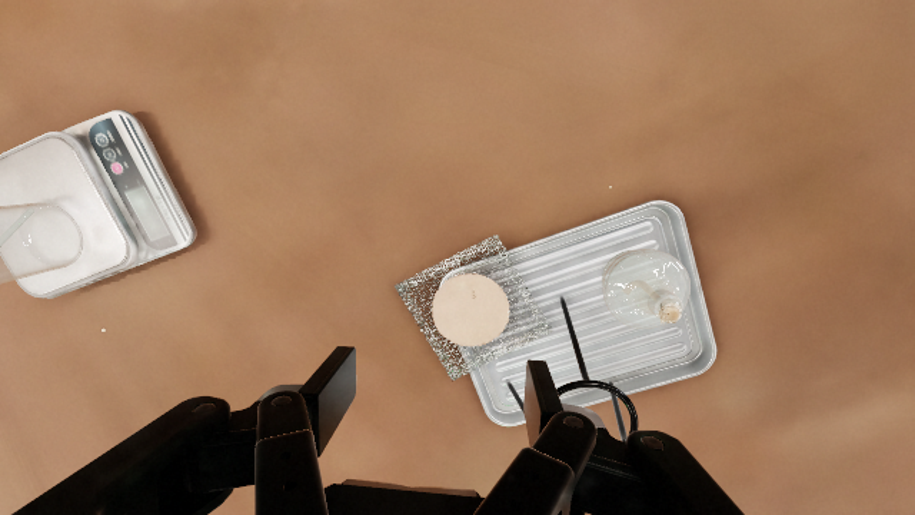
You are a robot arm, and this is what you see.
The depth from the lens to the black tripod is 316 millimetres.
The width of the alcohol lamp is 77 millimetres.
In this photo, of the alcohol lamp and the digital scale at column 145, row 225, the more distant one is the digital scale.
